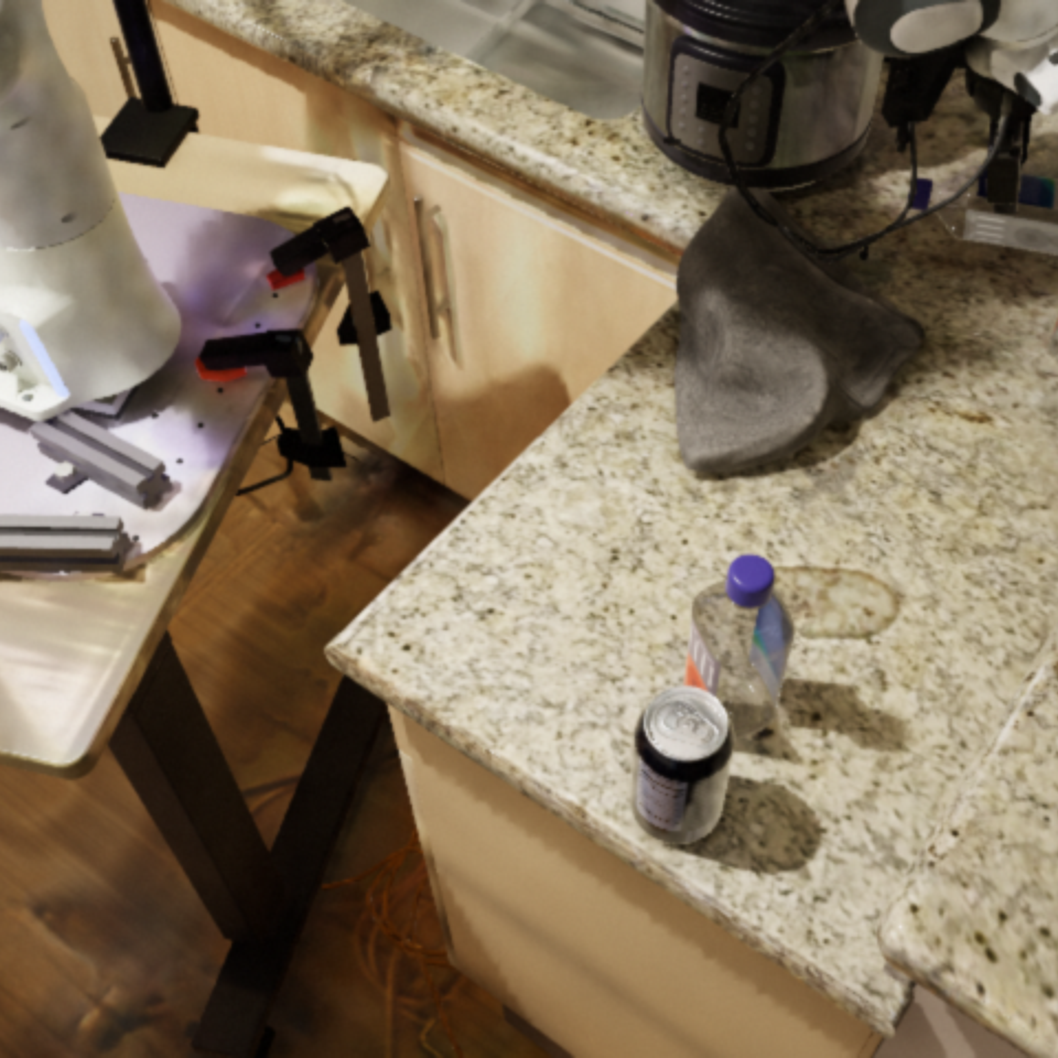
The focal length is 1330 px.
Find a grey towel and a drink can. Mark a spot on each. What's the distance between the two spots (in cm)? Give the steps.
Grey towel: at (754, 369), depth ≈ 114.1 cm
Drink can: at (699, 724), depth ≈ 86.1 cm
Offset in the image plane ≈ 26.9 cm
Depth offset = 114.1 - 86.1 = 28.0 cm
Straight-line distance = √(offset in the image plane² + depth offset²) = √(26.9² + 28.0²) = 38.8 cm
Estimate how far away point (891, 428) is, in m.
1.18
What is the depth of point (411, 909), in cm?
177.7
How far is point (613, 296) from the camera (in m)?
1.52
